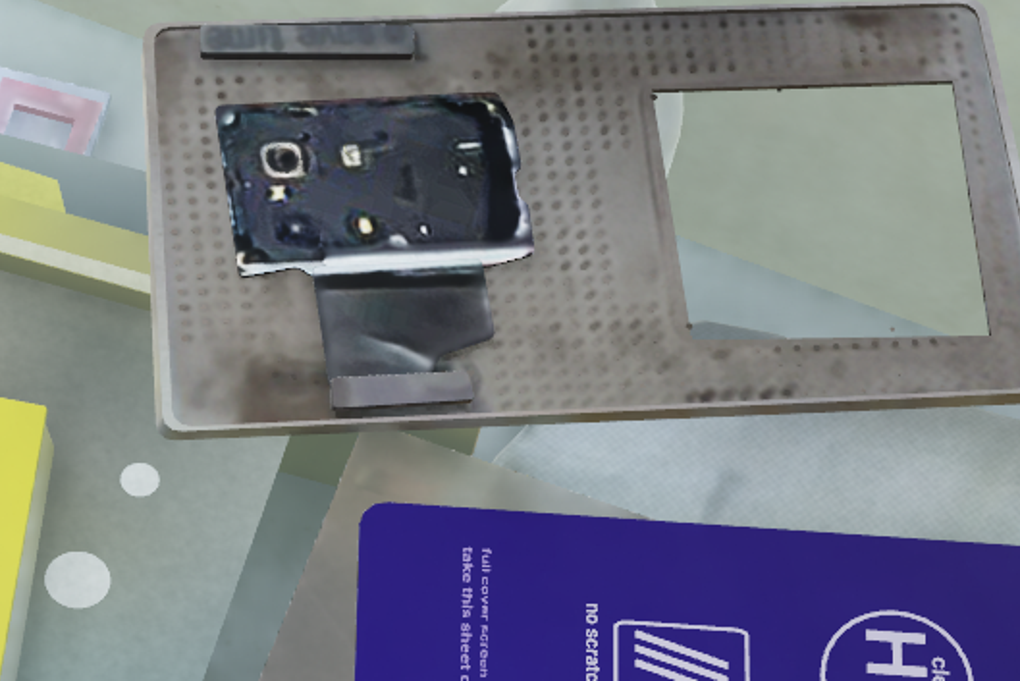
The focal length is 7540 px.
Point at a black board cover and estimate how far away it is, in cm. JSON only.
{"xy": [392, 218], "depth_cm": 168.5}
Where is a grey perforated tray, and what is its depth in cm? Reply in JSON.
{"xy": [587, 85], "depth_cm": 171.7}
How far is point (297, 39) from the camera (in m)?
1.705
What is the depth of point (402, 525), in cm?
164.9
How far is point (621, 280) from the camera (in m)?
1.689
